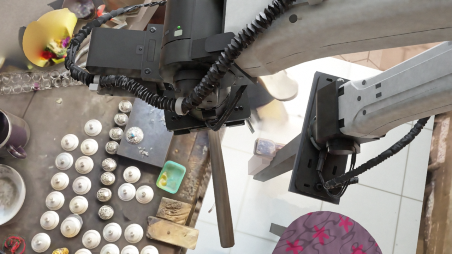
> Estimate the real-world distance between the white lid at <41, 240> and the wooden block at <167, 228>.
about 191 mm
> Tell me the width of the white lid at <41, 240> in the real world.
about 28 mm
